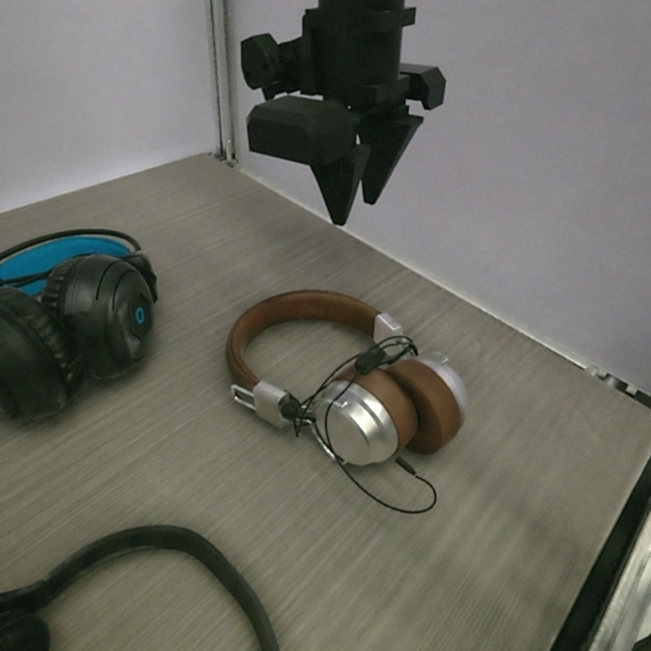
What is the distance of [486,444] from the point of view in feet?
1.29

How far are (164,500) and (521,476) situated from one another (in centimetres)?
27.3

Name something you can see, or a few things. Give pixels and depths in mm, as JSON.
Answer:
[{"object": "black headphones", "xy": [19, 627], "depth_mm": 229}, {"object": "brown headphones", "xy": [428, 413], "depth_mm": 338}]

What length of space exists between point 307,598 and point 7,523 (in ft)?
0.68

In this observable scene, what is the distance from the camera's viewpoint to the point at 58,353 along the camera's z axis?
0.34m

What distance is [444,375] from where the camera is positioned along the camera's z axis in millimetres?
351

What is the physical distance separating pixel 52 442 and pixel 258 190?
44.4cm

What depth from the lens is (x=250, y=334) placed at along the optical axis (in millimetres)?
443

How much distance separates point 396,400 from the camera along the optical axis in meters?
0.33

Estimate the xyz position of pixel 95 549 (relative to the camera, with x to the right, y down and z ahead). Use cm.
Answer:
(-13.7, 13.4, 28.3)

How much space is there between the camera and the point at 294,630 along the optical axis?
0.29 m

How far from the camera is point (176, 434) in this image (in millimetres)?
379

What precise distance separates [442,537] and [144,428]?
0.24 metres

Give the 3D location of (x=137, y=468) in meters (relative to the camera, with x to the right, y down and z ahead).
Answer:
(-0.141, 0.107, 0.355)

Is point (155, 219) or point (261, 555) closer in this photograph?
point (261, 555)

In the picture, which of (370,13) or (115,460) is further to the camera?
(115,460)

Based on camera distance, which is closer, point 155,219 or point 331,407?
point 331,407

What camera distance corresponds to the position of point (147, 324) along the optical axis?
408 mm
